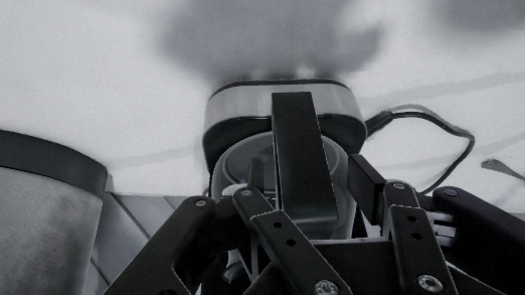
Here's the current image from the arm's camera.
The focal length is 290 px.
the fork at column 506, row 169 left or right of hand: right
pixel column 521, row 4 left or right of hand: right
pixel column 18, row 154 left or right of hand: left
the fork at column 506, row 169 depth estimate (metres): 0.40
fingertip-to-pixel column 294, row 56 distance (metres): 0.10
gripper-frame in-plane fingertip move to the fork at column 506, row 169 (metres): 0.32 right / 0.10 down
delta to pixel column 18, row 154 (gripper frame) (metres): 0.25 left / 0.03 down / 0.11 forward
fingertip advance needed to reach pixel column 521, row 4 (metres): 0.06
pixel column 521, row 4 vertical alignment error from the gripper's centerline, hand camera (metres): 0.10 up
